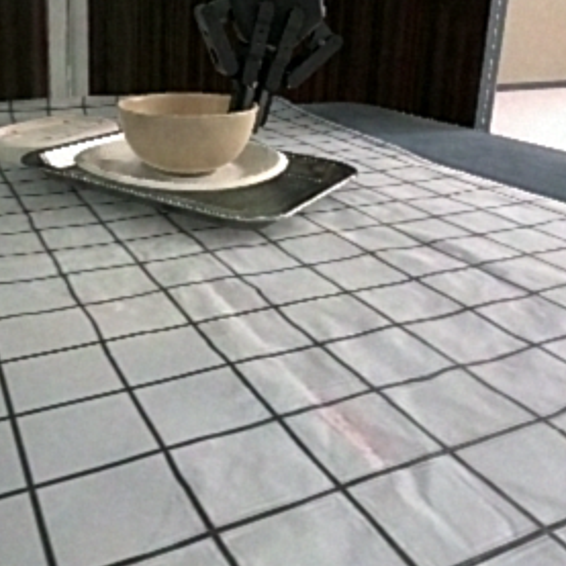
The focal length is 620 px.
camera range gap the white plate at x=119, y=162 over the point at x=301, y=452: 28.6 cm
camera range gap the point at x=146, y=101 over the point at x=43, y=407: 27.7 cm
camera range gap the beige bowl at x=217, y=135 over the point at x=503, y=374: 14.8 cm
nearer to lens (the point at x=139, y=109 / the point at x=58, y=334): the point at x=58, y=334
